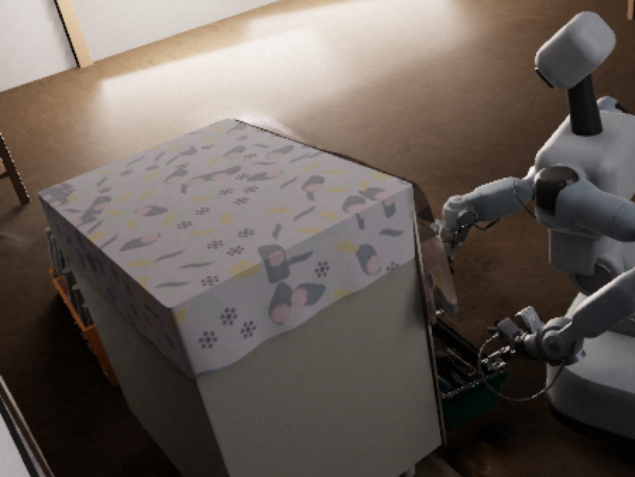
If I'm looking through this camera, how far away is pixel [122, 342]? 1.80 m
How far off is the white chest freezer @ [305, 352] from whoever took this picture? 1.47 m
In this photo, does pixel [398, 415] lie less than 0.8 m from the point the shot was taken from? no
Check which of pixel [244, 342] and pixel [569, 326] is farther from the camera. pixel [569, 326]
So how far away from us is pixel [515, 363] in this picture? 2.27 m
